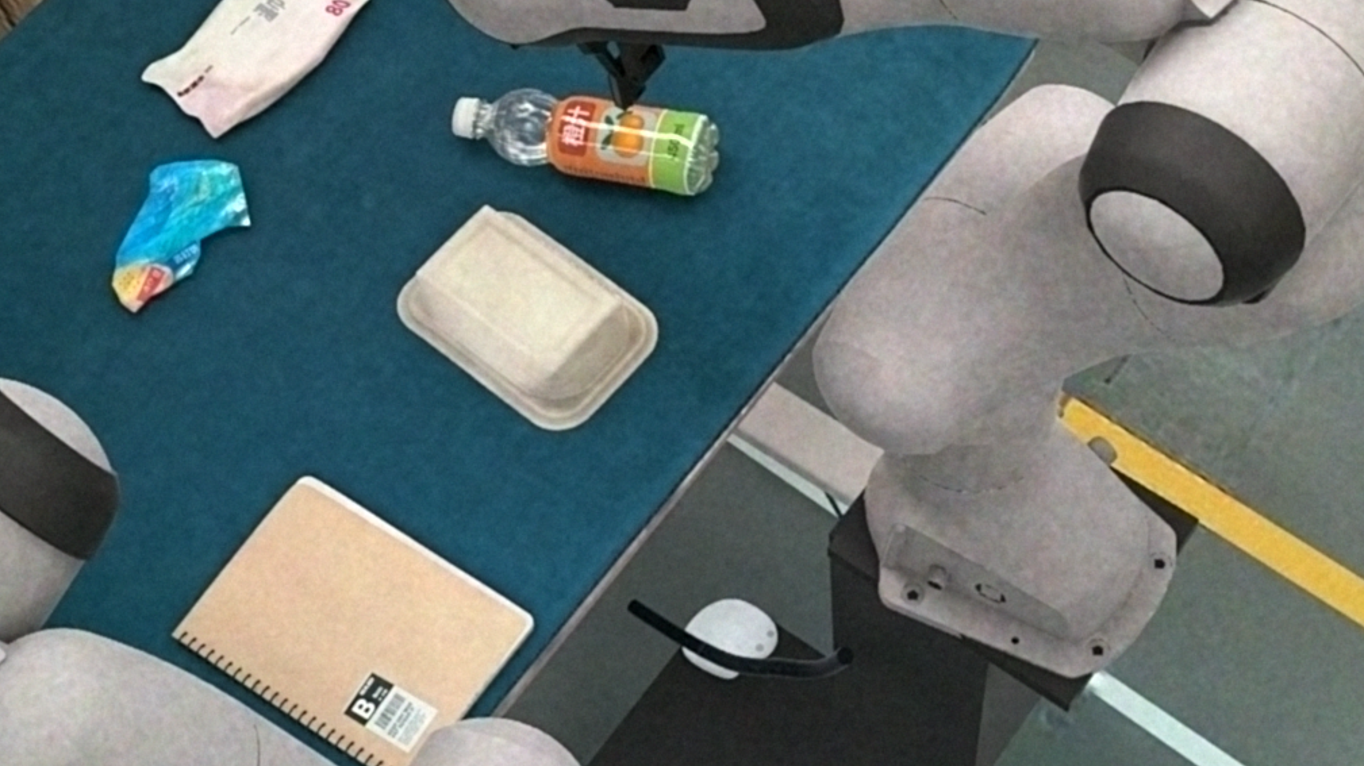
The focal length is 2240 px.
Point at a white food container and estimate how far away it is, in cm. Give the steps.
Pixel: (518, 297)
Edge pixels: (438, 250), (618, 387)
Apparent span = √((618 - 438)² + (387 - 250)²) = 226 px
Physical span ≈ 17.0 cm
Distance from the camera = focal length × physical span / apparent span = 2240 × 17.0 / 226 = 168.5 cm
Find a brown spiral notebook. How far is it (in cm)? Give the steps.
Pixel: (362, 649)
Edge pixels: (295, 718), (412, 540)
Apparent span = √((412 - 295)² + (718 - 540)²) = 213 px
Physical span ≈ 15.1 cm
Distance from the camera = focal length × physical span / apparent span = 2240 × 15.1 / 213 = 158.8 cm
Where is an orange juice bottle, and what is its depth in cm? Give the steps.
Pixel: (583, 149)
Edge pixels: (470, 120), (718, 158)
Apparent span = √((718 - 470)² + (158 - 120)²) = 251 px
Physical span ≈ 19.6 cm
Distance from the camera = focal length × physical span / apparent span = 2240 × 19.6 / 251 = 174.9 cm
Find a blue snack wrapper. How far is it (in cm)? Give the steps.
Pixel: (180, 187)
Edge pixels: (115, 269), (237, 168)
Apparent span = √((237 - 115)² + (269 - 168)²) = 158 px
Physical span ≈ 12.3 cm
Distance from the camera = focal length × physical span / apparent span = 2240 × 12.3 / 158 = 174.4 cm
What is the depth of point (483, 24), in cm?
117.0
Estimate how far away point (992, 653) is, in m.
1.55
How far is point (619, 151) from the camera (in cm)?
171.4
